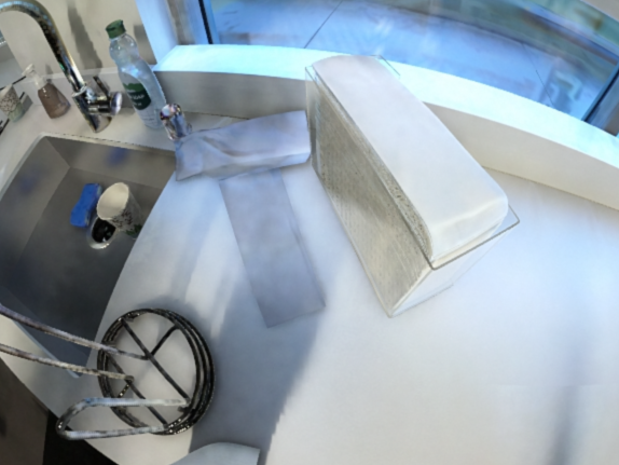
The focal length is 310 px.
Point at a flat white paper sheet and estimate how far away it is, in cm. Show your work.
Pixel: (277, 259)
Opposite edges: (241, 255), (301, 235)
Apparent size = √((301 − 241)² + (255 − 235)²) = 63 px
Actual size ≈ 8.5 cm
Depth = focal length × actual size / apparent size = 310 × 8.5 / 63 = 41.8 cm
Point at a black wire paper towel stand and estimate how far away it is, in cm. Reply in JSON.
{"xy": [100, 372], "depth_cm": 20.8}
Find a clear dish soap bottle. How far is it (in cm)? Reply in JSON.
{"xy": [126, 49], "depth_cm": 36.0}
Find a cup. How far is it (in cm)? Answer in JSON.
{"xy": [10, 107], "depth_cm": 51.6}
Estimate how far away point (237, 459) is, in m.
0.226
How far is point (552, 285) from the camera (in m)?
0.374
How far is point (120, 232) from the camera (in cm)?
59.1
